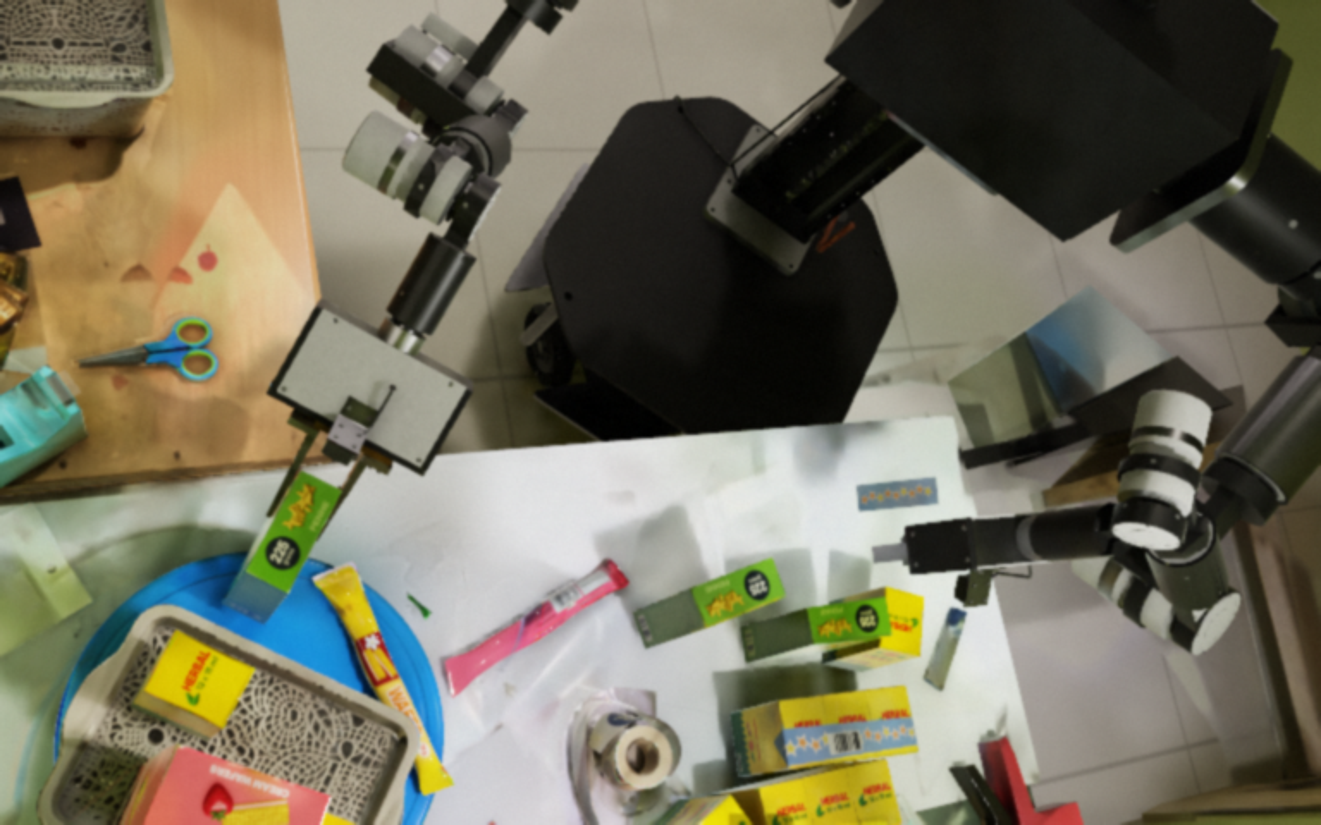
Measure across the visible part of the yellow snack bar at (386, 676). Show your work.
Actual size ≈ 21.9 cm
Opposite edges: (332, 568), (442, 788)
Size in the image = √((442 − 332)² + (788 − 568)²) = 246 px
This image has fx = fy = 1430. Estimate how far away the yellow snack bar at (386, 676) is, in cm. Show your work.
Distance from the camera = focal length × actual size / size in the image = 1430 × 21.9 / 246 = 127.3 cm
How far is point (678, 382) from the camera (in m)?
2.06
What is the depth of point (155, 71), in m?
1.30
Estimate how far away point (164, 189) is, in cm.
137.6
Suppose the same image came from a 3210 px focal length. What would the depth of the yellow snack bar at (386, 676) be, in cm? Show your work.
Distance from the camera = focal length × actual size / size in the image = 3210 × 21.9 / 246 = 285.8 cm
